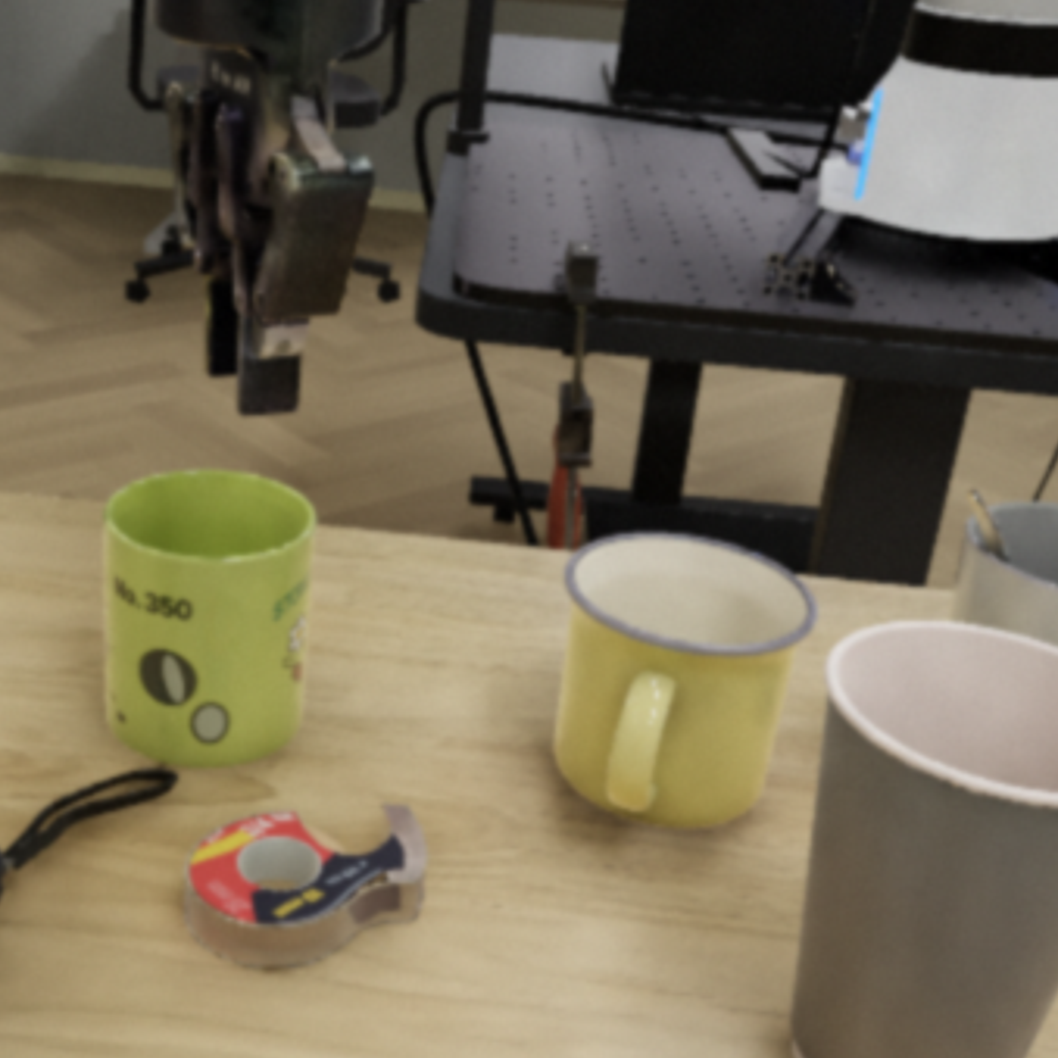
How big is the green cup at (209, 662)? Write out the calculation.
Actual span ≈ 12.5 cm
Edge pixels: (209, 472), (209, 766)
Apparent span = 766 − 472 = 294 px
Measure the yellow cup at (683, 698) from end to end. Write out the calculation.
Actual span ≈ 12.1 cm
Edge pixels: (676, 826), (694, 537)
Apparent span = √((694 − 676)² + (826 − 537)²) = 290 px
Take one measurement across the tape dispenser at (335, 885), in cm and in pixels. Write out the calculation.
Actual span ≈ 8.3 cm
Edge pixels: (184, 897), (424, 879)
Apparent span = √((424 − 184)² + (897 − 879)²) = 241 px
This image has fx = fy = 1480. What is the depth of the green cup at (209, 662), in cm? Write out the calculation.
Distance = focal length × actual span ÷ apparent span = 1480 × 12.5 ÷ 294 = 62.9 cm
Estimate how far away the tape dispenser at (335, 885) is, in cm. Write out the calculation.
Distance = focal length × actual span ÷ apparent span = 1480 × 8.3 ÷ 241 = 51.0 cm
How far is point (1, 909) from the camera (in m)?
0.513
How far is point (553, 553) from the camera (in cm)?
79.3
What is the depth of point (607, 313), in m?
0.951
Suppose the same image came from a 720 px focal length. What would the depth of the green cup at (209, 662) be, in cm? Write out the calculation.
Distance = focal length × actual span ÷ apparent span = 720 × 12.5 ÷ 294 = 30.6 cm
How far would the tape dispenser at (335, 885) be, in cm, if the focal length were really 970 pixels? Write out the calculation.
Distance = focal length × actual span ÷ apparent span = 970 × 8.3 ÷ 241 = 33.4 cm
